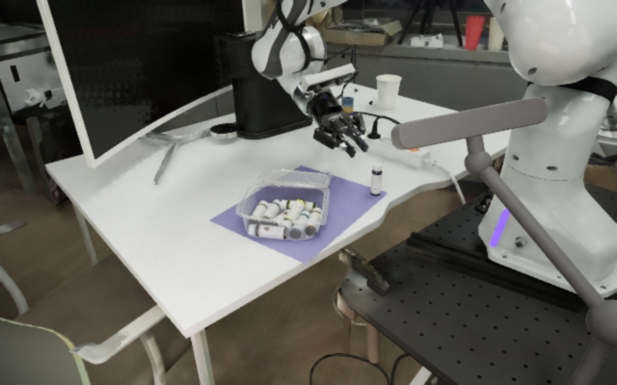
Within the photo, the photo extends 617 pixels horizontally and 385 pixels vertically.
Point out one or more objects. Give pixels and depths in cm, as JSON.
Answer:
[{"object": "tripod", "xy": [451, 3], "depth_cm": 213.9}, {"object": "open cardboard box", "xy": [345, 33], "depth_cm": 229.1}, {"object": "white paper cup", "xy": [386, 84], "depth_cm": 149.3}, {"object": "white carton", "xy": [427, 41], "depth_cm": 217.0}, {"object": "purple mat", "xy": [341, 195], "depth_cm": 101.7}, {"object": "red cup", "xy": [476, 27], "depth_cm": 206.8}]

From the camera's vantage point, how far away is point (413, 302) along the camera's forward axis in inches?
26.18

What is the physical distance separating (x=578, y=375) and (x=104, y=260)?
1193mm

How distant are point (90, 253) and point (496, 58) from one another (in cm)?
194.0

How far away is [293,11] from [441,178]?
0.538 metres

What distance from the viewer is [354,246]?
207.0 cm

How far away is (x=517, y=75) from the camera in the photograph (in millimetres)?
2094

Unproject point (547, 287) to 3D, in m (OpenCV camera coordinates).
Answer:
(0.356, 0.142, 0.648)

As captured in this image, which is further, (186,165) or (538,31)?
(186,165)

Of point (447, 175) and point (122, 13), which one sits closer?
point (122, 13)

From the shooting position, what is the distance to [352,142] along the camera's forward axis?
1.265 metres

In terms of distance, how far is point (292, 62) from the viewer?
99.7 cm

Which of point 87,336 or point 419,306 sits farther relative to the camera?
point 87,336

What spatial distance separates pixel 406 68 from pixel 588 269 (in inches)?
71.51

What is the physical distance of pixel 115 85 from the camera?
0.985 meters

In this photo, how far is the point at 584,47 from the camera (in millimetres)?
473

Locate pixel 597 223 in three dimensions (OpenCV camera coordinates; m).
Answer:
(0.415, 0.045, 0.623)

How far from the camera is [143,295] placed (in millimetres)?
1131
